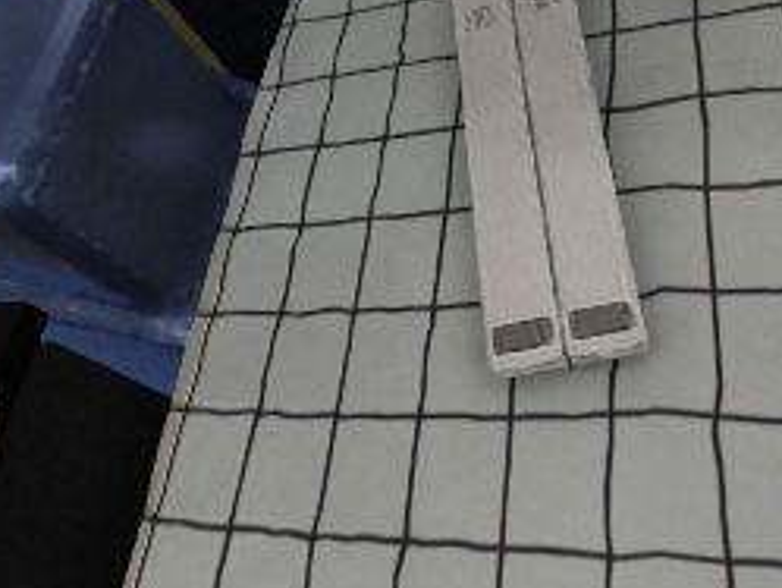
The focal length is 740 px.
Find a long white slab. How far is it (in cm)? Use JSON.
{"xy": [548, 92], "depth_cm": 32.5}
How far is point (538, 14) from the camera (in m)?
0.35
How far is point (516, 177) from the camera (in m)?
0.31
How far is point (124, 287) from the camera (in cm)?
51.2
